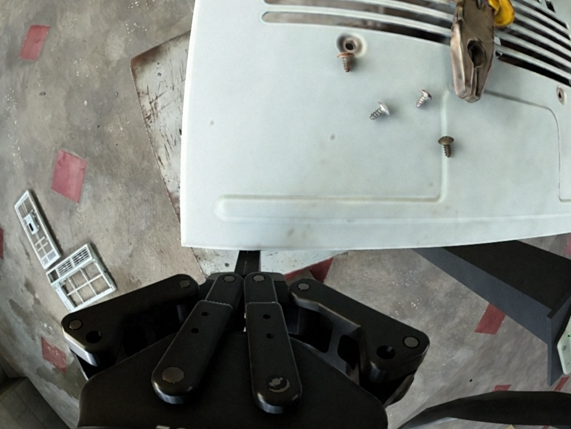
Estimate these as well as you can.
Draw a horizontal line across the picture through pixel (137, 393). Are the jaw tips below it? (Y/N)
N

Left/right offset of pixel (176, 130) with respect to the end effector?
Left by 14.8 cm

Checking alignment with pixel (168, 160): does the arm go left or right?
Left

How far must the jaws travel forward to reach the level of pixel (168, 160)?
30.4 cm

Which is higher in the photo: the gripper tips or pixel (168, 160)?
Pixel (168, 160)

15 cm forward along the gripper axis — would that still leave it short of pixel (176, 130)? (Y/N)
Y

